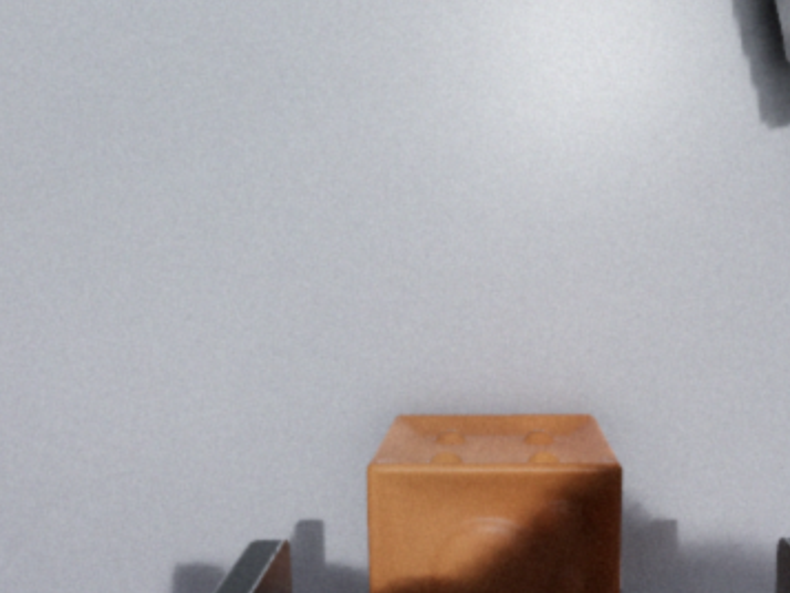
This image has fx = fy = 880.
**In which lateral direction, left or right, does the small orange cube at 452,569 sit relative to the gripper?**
Left.

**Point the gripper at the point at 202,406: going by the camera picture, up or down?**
Up.

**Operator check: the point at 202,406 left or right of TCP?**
Left.

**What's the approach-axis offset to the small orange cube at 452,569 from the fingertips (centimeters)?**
1.8 centimetres.

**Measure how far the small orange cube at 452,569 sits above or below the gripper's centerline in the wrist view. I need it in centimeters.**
0.9 centimetres down.

